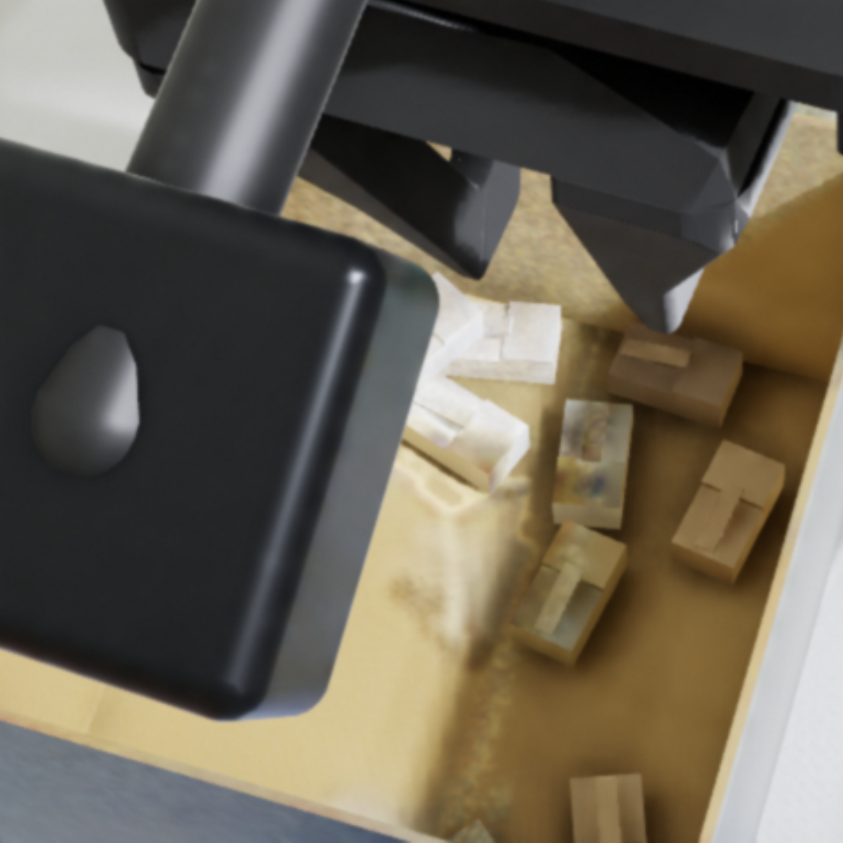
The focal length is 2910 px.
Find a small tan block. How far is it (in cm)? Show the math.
Location: (563, 572)
Edges: (538, 652), (599, 534)
Apparent size = √((599 − 538)² + (652 − 534)²) = 133 px
Actual size ≈ 2.2 cm
Distance from the camera = focal length × actual size ÷ apparent size = 2910 × 2.2 ÷ 133 = 48.1 cm
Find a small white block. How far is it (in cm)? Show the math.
Location: (528, 357)
Edges: (498, 379), (504, 305)
Apparent size = √((504 − 498)² + (379 − 305)²) = 74 px
Actual size ≈ 1.3 cm
Distance from the camera = focal length × actual size ÷ apparent size = 2910 × 1.3 ÷ 74 = 51.1 cm
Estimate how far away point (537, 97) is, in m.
0.291
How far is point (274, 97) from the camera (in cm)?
24.9
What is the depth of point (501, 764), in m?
0.484
